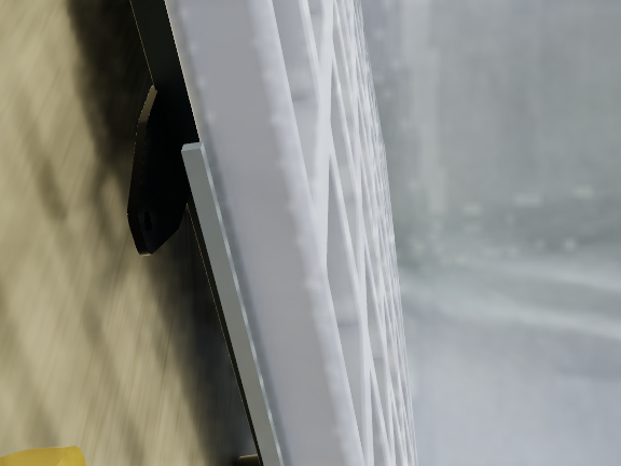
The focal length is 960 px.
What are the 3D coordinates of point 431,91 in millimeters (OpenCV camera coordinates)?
(56, -66, 443)

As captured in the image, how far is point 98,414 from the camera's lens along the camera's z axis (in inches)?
8.33

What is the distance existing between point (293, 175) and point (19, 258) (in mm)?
115

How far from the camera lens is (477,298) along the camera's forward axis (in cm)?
44.5

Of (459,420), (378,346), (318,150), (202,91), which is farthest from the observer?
(459,420)

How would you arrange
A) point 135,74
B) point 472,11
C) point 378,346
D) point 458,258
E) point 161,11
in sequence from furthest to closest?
1. point 458,258
2. point 472,11
3. point 135,74
4. point 161,11
5. point 378,346

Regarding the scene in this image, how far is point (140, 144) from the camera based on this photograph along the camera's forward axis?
209mm

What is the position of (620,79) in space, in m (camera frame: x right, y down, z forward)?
(0.144, -0.071, 0.442)

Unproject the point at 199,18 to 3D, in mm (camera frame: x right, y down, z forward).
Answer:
(-8, -16, 73)

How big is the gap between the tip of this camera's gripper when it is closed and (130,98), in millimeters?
198

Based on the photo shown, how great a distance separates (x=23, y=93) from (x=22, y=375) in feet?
0.186

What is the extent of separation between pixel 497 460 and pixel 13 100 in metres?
0.238

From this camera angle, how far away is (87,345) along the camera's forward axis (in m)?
0.211

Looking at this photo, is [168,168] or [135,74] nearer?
[168,168]

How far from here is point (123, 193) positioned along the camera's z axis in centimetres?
25.2

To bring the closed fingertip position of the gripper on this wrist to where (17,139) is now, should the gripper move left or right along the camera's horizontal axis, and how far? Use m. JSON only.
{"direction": "left", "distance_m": 0.064}

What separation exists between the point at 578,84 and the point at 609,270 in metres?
0.088

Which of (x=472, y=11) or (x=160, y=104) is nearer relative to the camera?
(x=160, y=104)

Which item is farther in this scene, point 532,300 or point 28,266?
point 532,300

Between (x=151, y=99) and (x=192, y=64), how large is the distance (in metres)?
0.152

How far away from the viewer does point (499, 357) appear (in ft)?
1.332

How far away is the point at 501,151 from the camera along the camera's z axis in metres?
0.459

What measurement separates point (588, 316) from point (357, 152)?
26.3 centimetres

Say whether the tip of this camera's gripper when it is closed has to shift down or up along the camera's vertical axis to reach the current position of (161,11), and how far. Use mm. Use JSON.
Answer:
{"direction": "up", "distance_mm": 72}

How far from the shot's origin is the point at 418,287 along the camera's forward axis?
0.459m

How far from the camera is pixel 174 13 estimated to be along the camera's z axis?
7.3 cm

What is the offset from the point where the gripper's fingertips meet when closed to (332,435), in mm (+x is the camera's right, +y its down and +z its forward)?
(-6, -3, 0)
